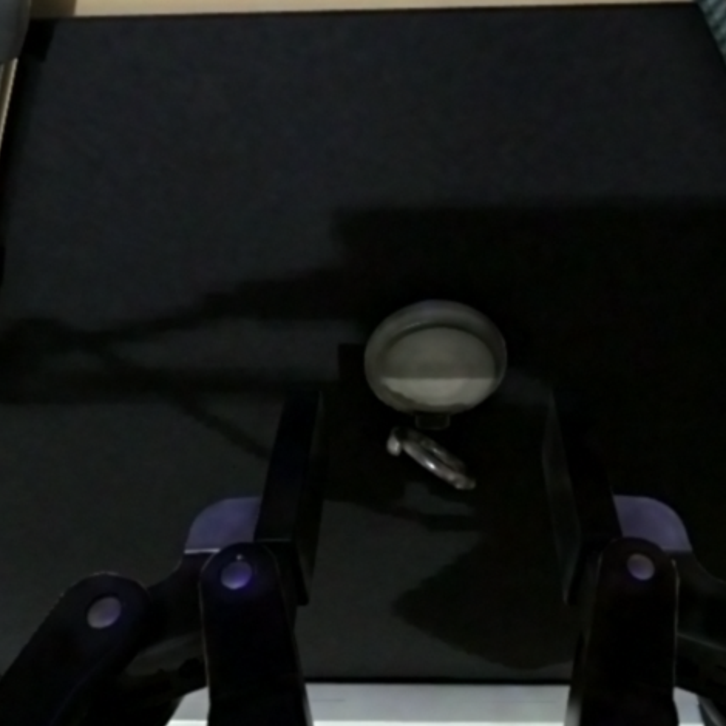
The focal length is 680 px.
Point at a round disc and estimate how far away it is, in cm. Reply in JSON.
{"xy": [451, 360], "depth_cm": 15.5}
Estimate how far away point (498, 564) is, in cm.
22.9
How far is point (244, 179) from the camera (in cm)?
13.6
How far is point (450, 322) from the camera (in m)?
0.15
